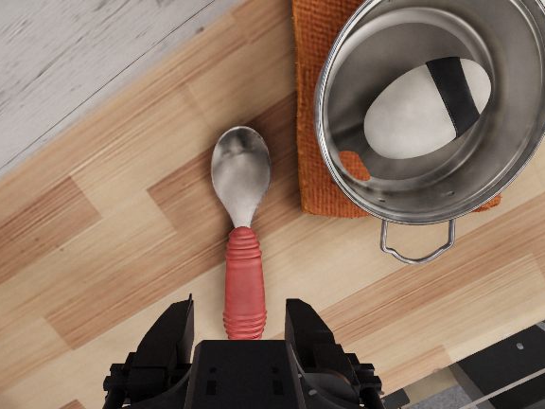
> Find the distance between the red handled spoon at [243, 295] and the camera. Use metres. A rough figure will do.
Around 0.19 metres.
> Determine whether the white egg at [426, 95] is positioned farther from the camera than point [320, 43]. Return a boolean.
false
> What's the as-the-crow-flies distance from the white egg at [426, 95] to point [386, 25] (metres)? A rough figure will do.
About 0.05 metres.
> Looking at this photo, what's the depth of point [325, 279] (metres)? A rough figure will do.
Approximately 0.21 metres.
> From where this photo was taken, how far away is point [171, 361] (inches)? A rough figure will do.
It's 5 inches away.
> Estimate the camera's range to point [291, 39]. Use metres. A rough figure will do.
Maybe 0.17 metres.
